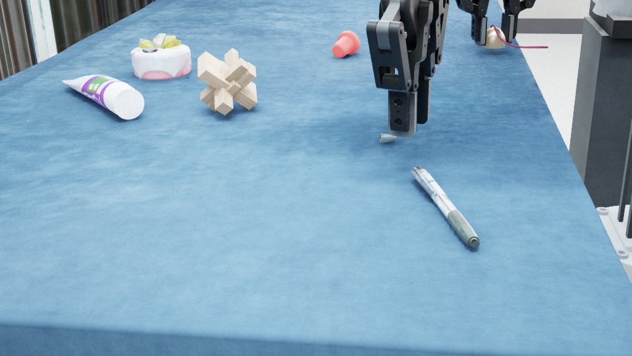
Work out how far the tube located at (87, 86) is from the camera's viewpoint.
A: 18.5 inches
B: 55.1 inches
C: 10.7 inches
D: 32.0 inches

D

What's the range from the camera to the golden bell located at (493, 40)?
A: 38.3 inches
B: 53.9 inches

A

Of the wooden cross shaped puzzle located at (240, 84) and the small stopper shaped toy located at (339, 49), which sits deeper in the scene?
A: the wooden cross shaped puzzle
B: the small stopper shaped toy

B

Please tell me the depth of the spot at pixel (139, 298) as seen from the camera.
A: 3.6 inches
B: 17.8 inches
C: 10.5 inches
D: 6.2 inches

B

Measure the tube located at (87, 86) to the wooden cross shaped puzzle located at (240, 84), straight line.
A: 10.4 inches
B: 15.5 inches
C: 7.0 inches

C

